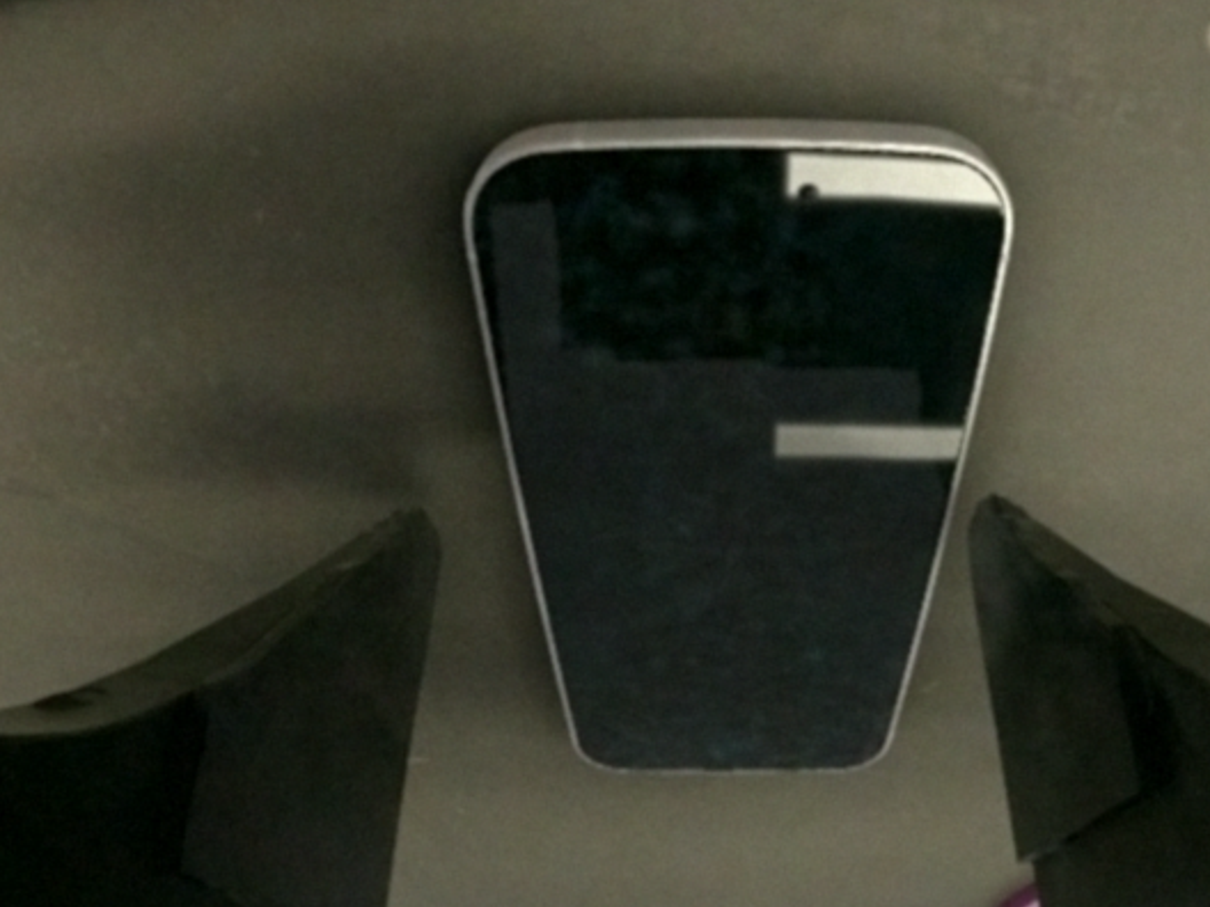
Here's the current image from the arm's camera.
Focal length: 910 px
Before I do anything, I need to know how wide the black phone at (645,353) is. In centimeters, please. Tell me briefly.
The true width of the black phone at (645,353) is 7.1 centimeters.

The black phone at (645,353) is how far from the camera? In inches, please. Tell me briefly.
The black phone at (645,353) sits 4.9 inches from the camera.

